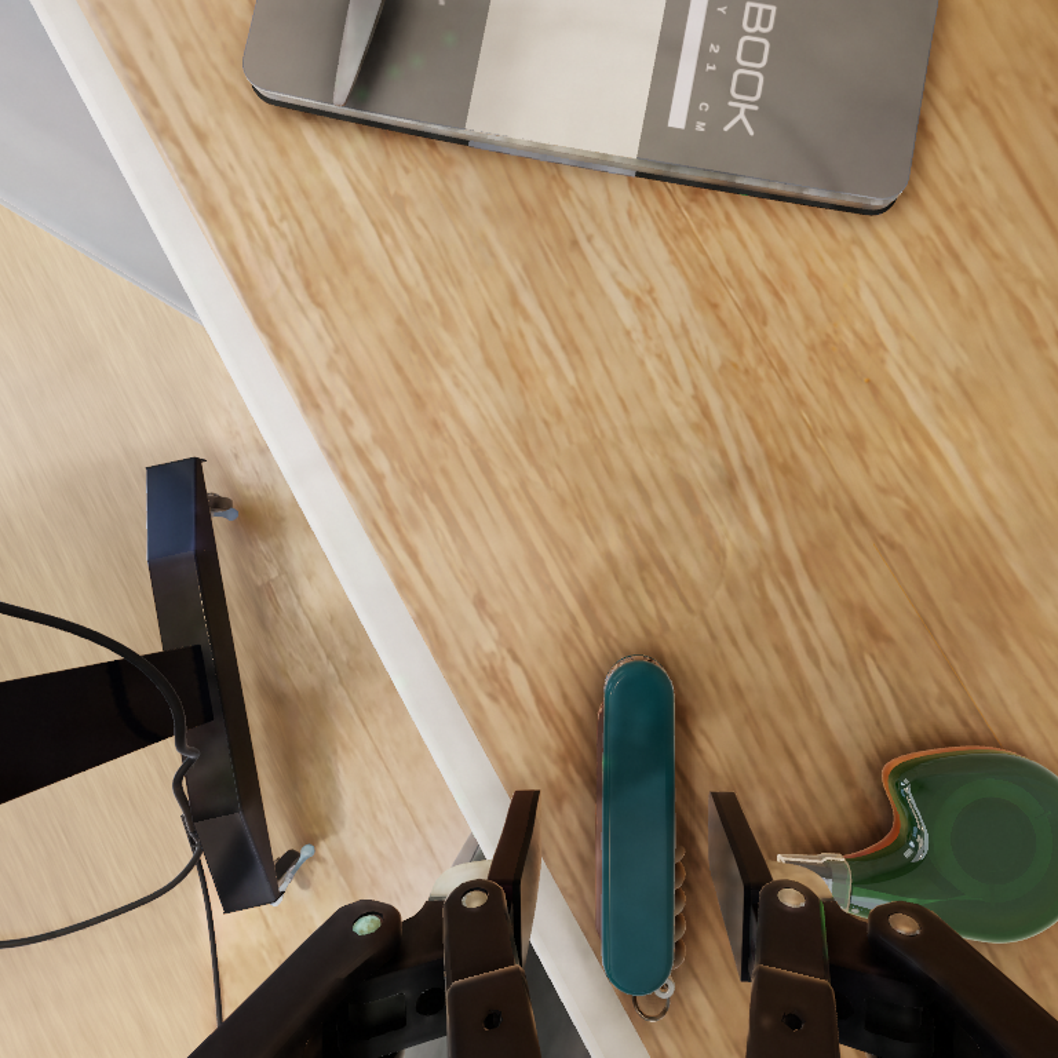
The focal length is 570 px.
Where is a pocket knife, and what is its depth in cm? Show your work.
Pixel: (631, 882)
Opposite edges: (595, 838), (674, 838)
Apparent span = 674 - 595 = 79 px
True span: about 2.2 cm
Distance from the camera = focal length * true span / apparent span = 570 * 2.2 / 79 = 15.9 cm
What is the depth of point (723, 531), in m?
0.177
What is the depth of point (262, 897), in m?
0.763
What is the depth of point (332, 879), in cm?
88.2
